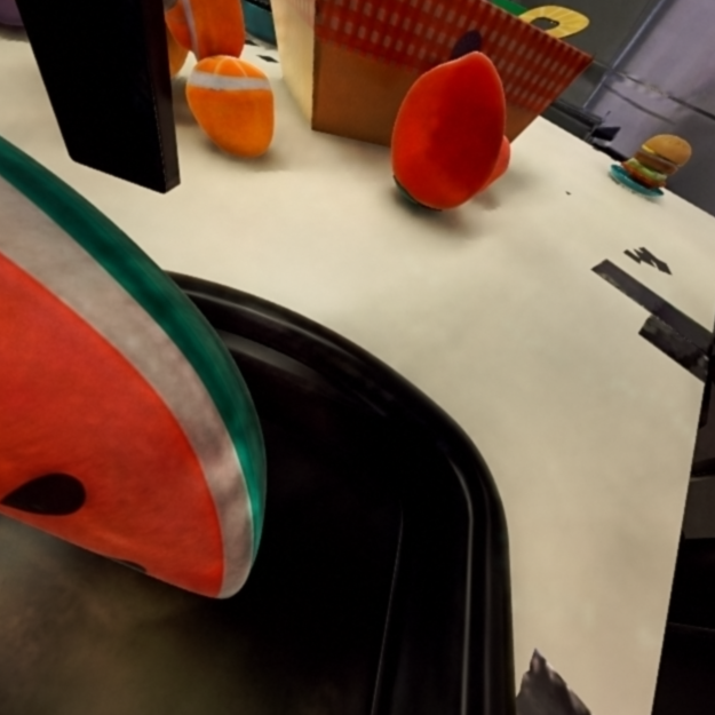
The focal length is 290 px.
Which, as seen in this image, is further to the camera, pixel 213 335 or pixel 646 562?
pixel 646 562

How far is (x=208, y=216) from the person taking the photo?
0.156 meters

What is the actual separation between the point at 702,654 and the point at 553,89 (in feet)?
1.831

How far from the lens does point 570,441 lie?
5.66 inches

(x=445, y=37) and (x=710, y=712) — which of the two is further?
(x=710, y=712)

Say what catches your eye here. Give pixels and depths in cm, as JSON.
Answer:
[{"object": "red tomato plush", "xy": [446, 145], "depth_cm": 20.2}, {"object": "orange half plush", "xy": [232, 85], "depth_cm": 17.7}, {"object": "toy hamburger", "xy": [667, 143], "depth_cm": 54.7}]

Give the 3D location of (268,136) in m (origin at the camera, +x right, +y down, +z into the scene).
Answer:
(-0.064, -0.145, 0.206)

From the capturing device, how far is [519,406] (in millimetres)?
147

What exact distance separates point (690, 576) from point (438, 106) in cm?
55.7

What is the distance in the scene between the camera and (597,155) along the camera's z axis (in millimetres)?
711

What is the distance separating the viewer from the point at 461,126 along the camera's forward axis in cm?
19.9

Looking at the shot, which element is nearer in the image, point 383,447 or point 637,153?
point 383,447

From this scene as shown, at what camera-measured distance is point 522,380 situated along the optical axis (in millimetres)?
160

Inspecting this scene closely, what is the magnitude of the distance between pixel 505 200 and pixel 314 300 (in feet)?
0.926

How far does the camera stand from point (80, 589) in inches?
2.14

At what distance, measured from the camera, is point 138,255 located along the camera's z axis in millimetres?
52

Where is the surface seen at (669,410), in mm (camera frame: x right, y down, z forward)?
(182, 35, 190)

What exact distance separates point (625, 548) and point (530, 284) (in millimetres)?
172
